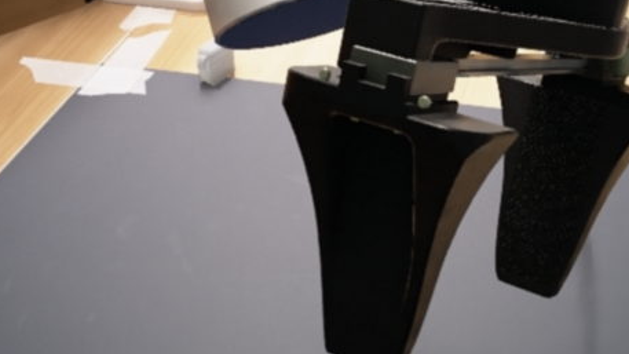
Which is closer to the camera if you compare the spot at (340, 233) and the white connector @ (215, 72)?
the spot at (340, 233)

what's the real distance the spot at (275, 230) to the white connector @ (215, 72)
approximately 16.7 cm

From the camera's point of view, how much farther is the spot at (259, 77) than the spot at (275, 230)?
approximately 14.3 cm

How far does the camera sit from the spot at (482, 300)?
approximately 55.8 cm

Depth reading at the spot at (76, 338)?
approximately 54.5 cm

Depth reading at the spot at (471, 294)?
approximately 56.2 cm

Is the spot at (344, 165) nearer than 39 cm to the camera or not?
yes

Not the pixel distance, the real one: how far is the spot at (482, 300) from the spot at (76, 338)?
approximately 19.4 cm

